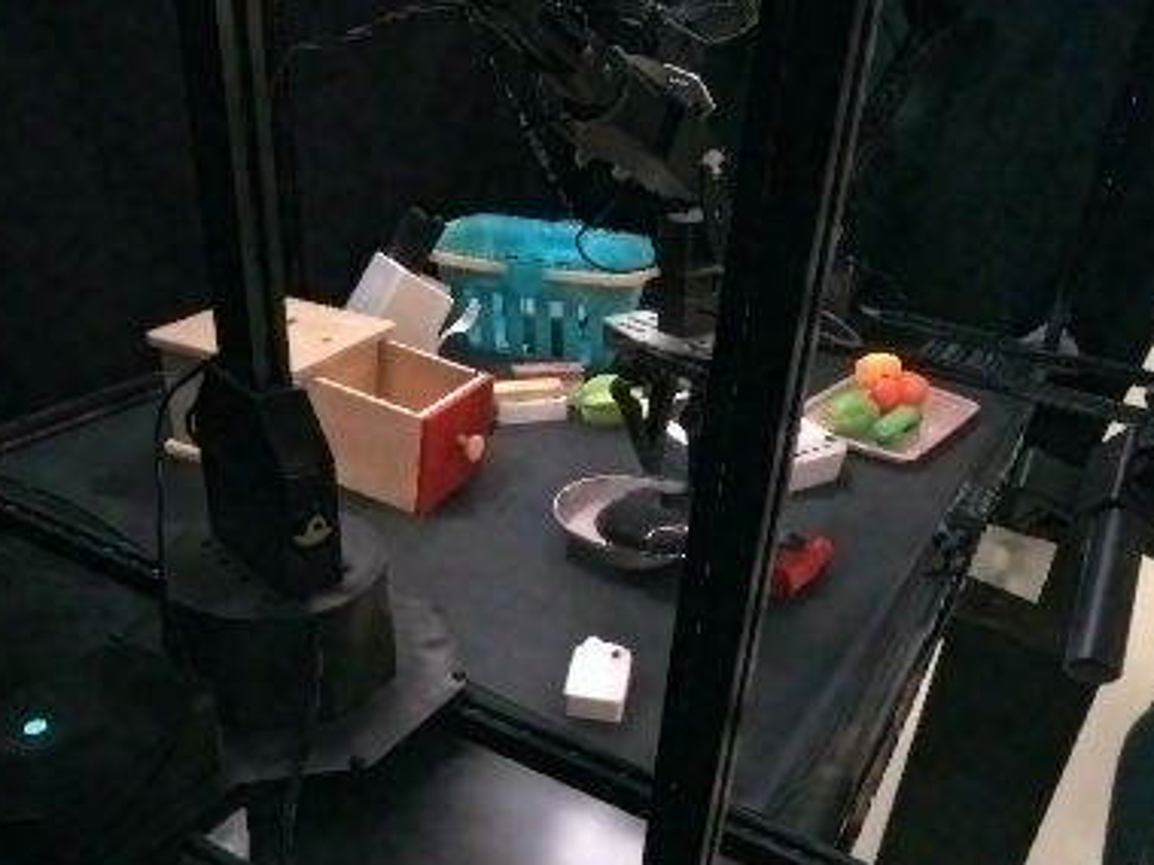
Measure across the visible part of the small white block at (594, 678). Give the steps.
Physical span: about 3.7 cm
Edge pixels: (569, 674), (626, 684)
Span in pixels = sqrt((626 - 569)^2 + (684 - 674)^2) = 58 px
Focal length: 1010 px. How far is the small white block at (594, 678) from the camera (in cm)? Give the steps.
Depth = focal length * physical span / span in pixels = 1010 * 3.7 / 58 = 64.4 cm
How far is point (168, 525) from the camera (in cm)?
78.3
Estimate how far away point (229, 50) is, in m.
0.42
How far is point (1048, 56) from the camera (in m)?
1.21
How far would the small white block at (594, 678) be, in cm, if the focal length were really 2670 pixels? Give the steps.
Depth = focal length * physical span / span in pixels = 2670 * 3.7 / 58 = 170.3 cm
